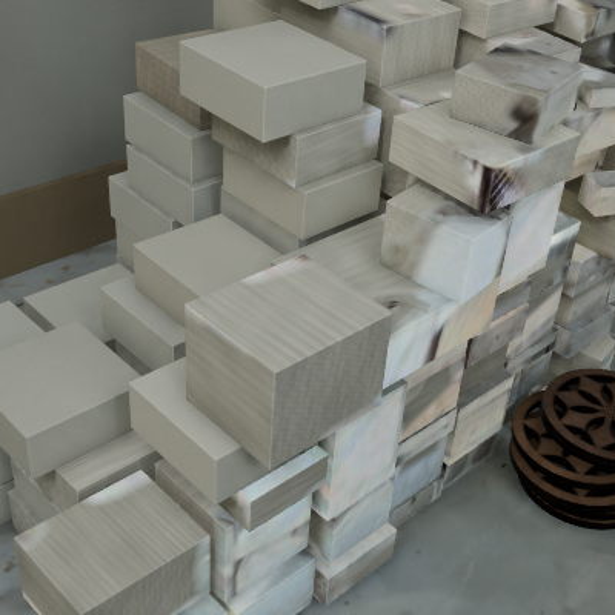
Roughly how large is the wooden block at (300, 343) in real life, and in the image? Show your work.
True span ≈ 14.2 cm
Edge pixels: (195, 406), (374, 300)
Span in the image = √((374 − 195)² + (406 − 300)²) = 208 px
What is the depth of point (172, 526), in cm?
68.5
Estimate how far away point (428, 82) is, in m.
0.791
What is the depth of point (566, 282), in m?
0.943
